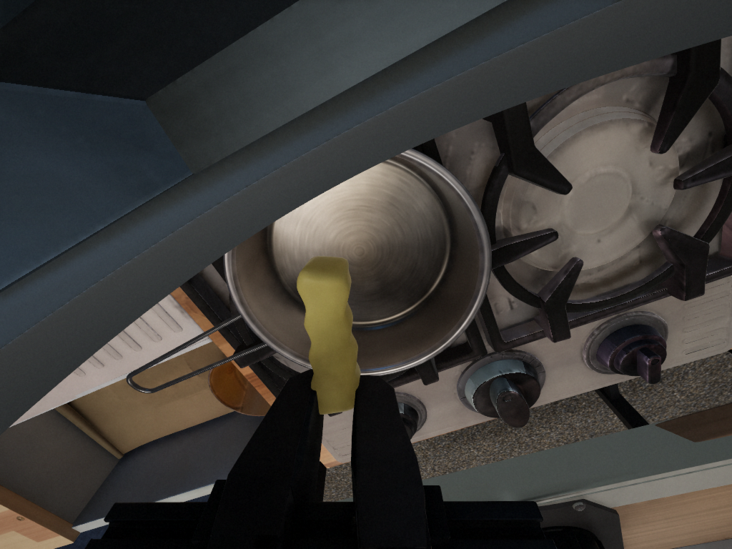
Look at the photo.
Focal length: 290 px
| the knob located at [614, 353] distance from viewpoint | 17 centimetres |
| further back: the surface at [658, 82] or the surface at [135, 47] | the surface at [658, 82] |
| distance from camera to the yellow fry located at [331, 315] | 8 centimetres |
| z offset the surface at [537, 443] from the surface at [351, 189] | 97 centimetres |
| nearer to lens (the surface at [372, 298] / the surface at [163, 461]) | the surface at [372, 298] |
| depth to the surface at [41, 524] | 31 centimetres |
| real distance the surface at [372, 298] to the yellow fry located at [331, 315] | 7 centimetres |
